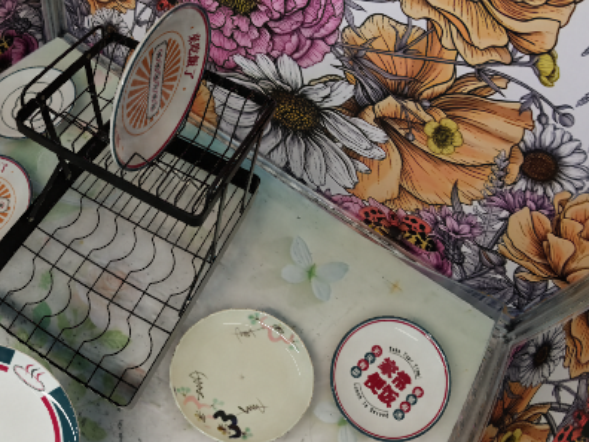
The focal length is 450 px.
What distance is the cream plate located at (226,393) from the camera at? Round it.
0.58 meters

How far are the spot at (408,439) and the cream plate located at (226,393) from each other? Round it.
0.27 meters

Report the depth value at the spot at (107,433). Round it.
0.52 meters

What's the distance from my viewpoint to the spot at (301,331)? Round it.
0.66 meters

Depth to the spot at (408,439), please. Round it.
0.58 meters

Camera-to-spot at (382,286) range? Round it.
0.73 meters

